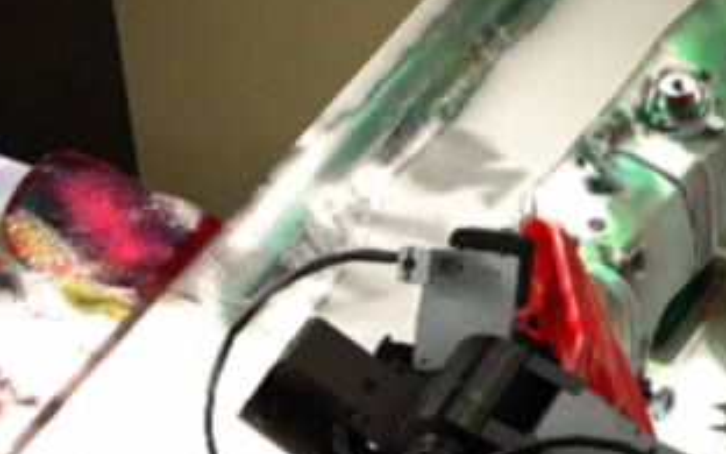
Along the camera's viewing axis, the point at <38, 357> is 3.02 metres out.
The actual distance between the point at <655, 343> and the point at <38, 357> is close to 0.44 metres.
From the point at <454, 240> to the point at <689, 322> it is 0.70 metres.
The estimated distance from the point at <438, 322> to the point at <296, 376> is 0.11 metres.
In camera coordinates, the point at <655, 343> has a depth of 2.94 metres.
